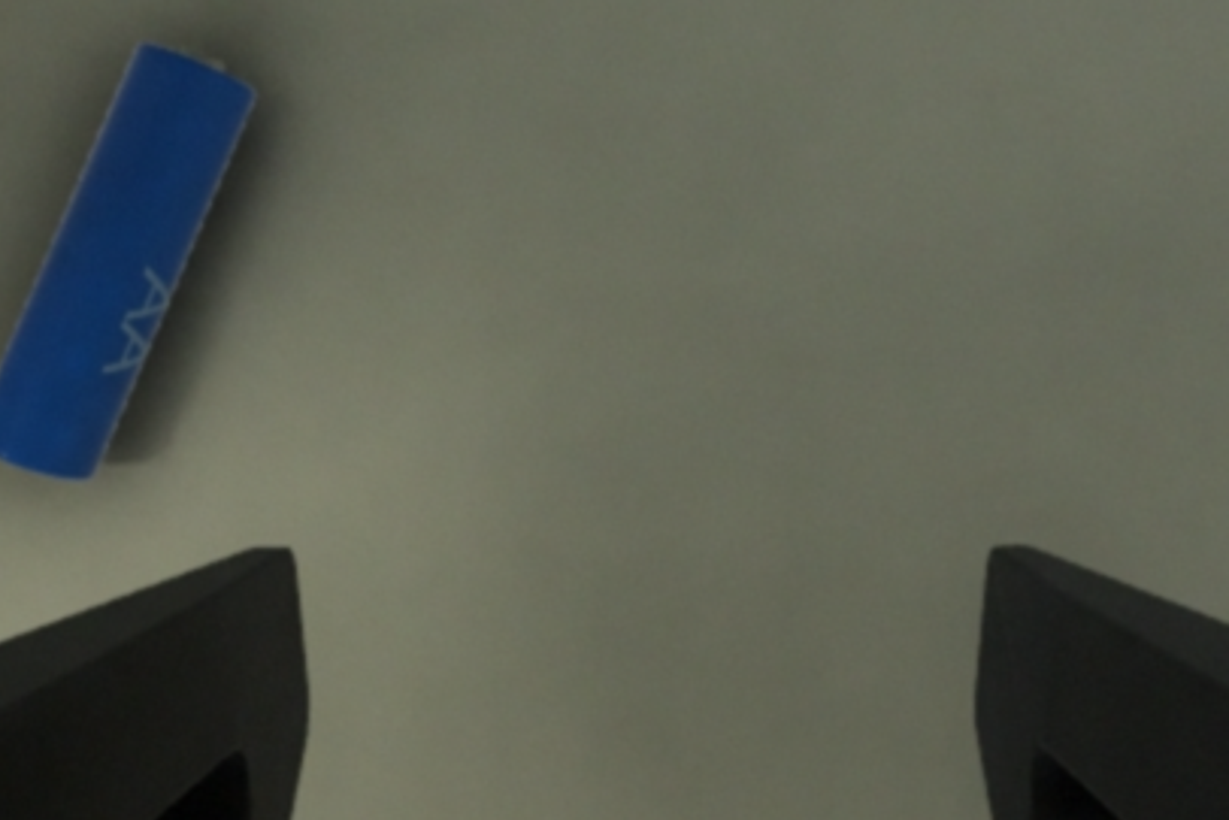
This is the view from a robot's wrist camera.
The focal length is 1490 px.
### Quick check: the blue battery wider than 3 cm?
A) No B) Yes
A

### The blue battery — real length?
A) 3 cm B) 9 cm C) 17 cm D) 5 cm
D

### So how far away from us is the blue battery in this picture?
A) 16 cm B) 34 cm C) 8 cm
A

